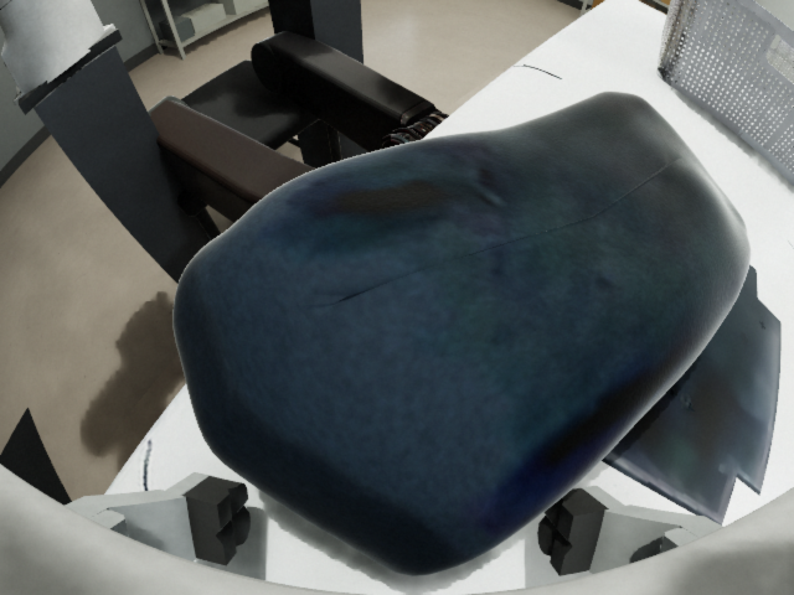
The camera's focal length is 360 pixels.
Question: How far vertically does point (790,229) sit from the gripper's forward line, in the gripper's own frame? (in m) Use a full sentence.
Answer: According to the wrist camera, point (790,229) sits relative to the claw's center line at 0.117 m up.

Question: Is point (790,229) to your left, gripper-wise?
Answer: No

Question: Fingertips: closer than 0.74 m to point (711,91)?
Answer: Yes

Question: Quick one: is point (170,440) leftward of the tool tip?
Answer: Yes

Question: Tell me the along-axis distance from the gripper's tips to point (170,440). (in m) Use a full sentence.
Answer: Ignoring sideways offset, point (170,440) is ahead of the fingertips along the tool axis by 0.017 m.

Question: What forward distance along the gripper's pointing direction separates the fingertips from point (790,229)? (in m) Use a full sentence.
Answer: In the pointing direction, the distance still to close between the jaws and point (790,229) is 0.062 m.

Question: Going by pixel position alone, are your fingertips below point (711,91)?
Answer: Yes.

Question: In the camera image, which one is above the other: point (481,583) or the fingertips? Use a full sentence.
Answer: In the camera image, the fingertips are above point (481,583).

